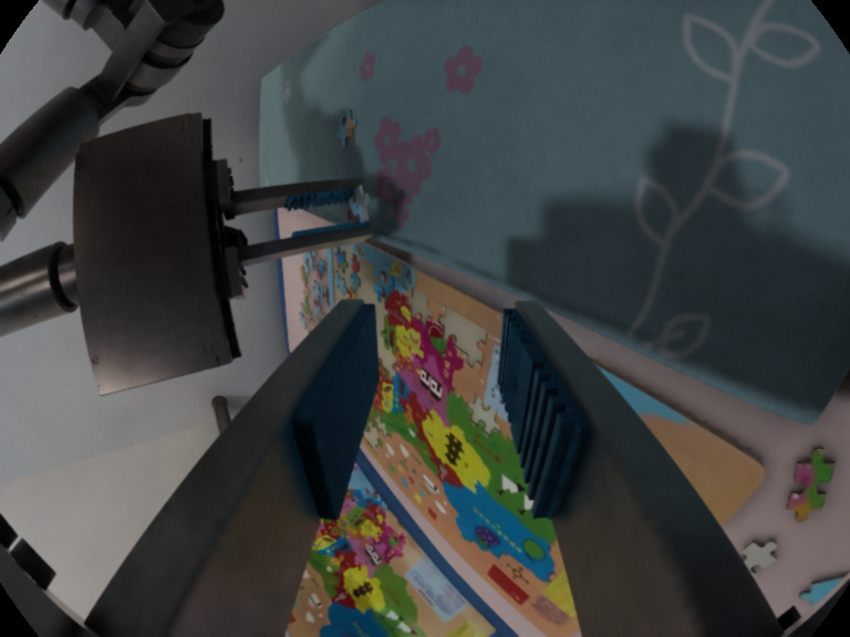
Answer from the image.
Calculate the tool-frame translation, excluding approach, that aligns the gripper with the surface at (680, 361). 3.5 inches right; 0.6 inches down.
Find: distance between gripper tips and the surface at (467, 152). 4.5 inches.
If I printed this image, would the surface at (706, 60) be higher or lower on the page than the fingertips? Higher.
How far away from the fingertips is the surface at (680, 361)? 3.6 inches.
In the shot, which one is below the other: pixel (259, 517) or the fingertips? Pixel (259, 517).
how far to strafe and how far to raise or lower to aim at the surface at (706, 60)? 3.4 inches right; 3.7 inches up.
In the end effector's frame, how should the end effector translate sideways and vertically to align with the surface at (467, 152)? 0.6 inches right; 2.3 inches up.
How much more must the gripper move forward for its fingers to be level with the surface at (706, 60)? 0.4 inches.
